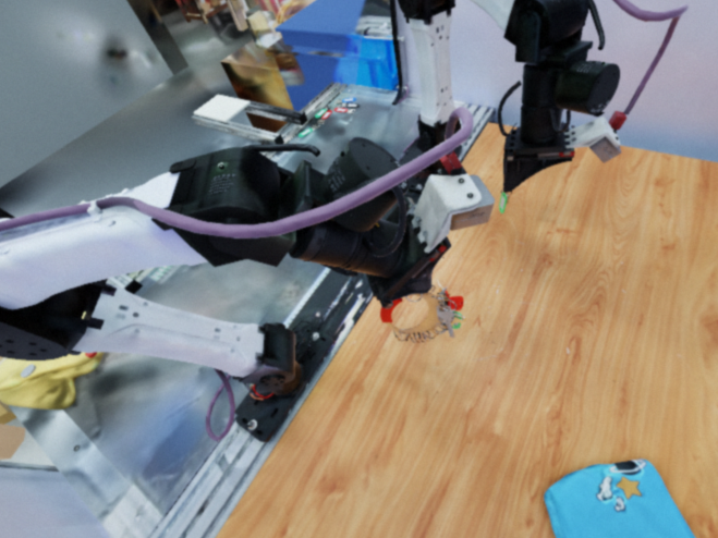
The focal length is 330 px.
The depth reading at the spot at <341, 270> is 383mm.
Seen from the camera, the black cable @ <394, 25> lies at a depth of 927mm.
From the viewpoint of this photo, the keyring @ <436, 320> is 497mm away.
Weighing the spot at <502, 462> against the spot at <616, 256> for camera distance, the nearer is the spot at <502, 462>.
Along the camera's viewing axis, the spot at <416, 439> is 516mm out.
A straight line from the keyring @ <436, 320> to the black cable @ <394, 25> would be 879mm long.
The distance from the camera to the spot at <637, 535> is 392mm.
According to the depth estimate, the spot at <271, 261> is 269mm from the camera.
